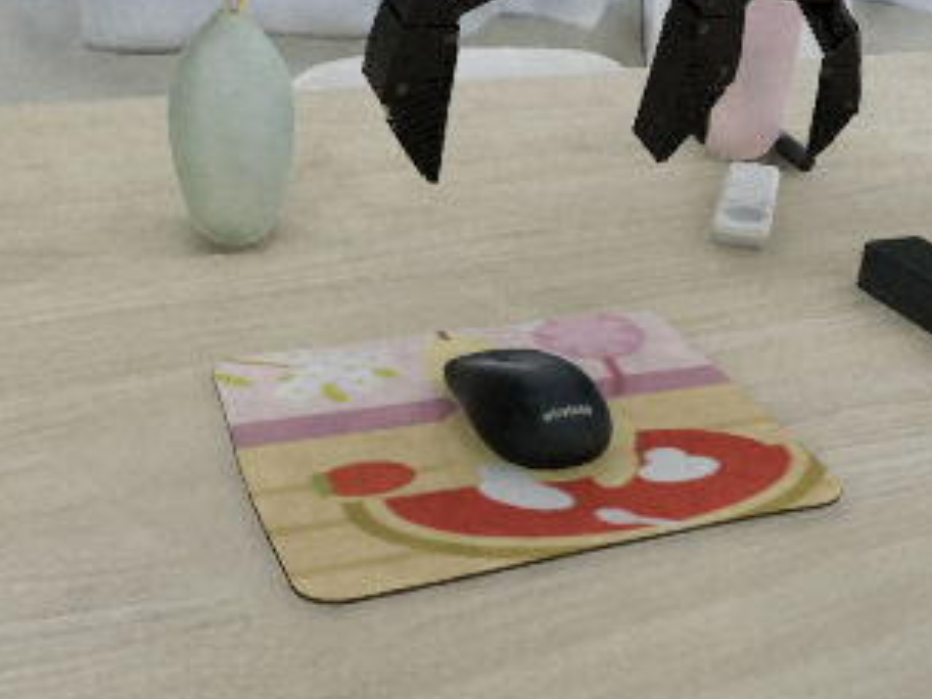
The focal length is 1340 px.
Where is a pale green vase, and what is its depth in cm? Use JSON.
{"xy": [219, 108], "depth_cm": 75.8}
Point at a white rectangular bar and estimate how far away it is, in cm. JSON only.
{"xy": [749, 182], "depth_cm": 96.4}
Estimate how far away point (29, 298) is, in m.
0.725
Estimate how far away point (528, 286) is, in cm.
80.0
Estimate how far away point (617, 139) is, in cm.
107.0
